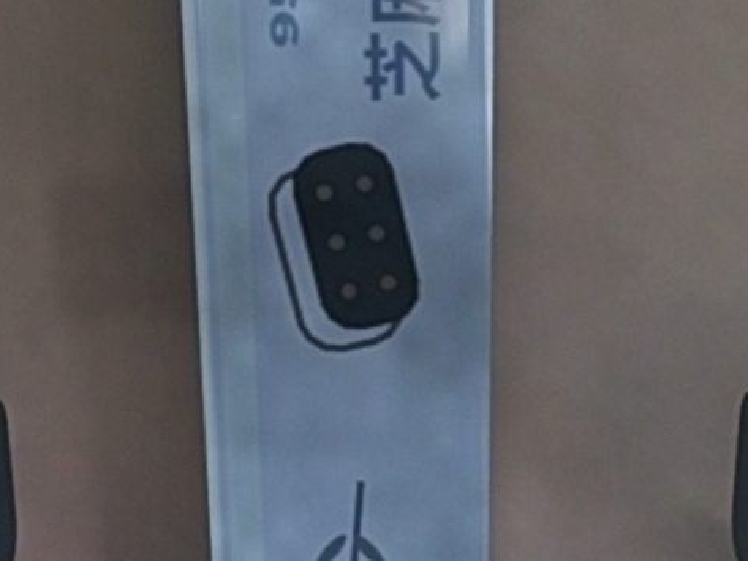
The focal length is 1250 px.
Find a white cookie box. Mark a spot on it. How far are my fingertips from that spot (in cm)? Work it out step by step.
Where the fingertips would meet: at (374, 448), depth: about 15.3 cm
White cookie box: at (282, 56), depth: about 17.6 cm
Ahead = object depth - fingertip depth = 17.6 - 15.3 = 2.3 cm
Right of the fingertips: about -1.3 cm
Down from the fingertips: about -5.1 cm
Distance = sqrt(ahead^2 + right^2 + down^2) = sqrt(2.3^2 + (-1.3)^2 + (-5.1)^2) = 5.7 cm
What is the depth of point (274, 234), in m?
0.182
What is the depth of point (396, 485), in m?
0.193
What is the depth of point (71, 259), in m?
0.234
